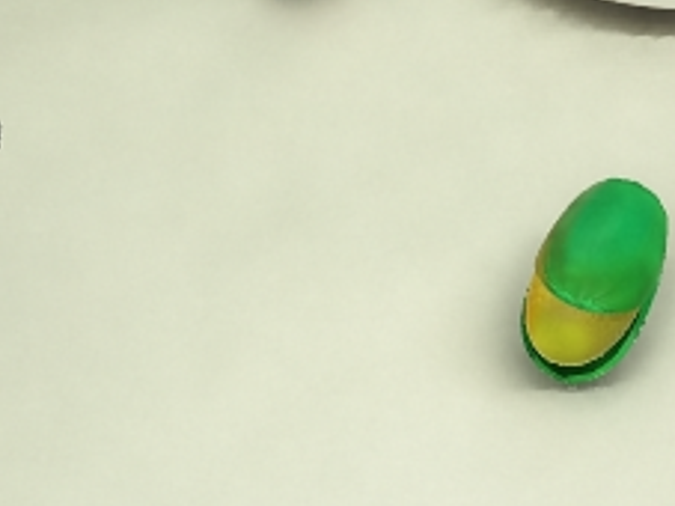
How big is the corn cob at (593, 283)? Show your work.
True size ≈ 7.3 cm
Edge pixels: (561, 380), (628, 178)
Apparent size = √((628 - 561)² + (380 - 178)²) = 213 px
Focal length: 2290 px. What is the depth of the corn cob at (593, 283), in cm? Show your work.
Distance = focal length · true size / apparent size = 2290 · 7.3 / 213 = 78.5 cm
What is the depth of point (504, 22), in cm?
87.4
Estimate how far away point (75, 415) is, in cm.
73.8
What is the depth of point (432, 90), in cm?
84.7
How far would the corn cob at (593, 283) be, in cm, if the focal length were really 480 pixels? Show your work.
Distance = focal length · true size / apparent size = 480 · 7.3 / 213 = 16.5 cm
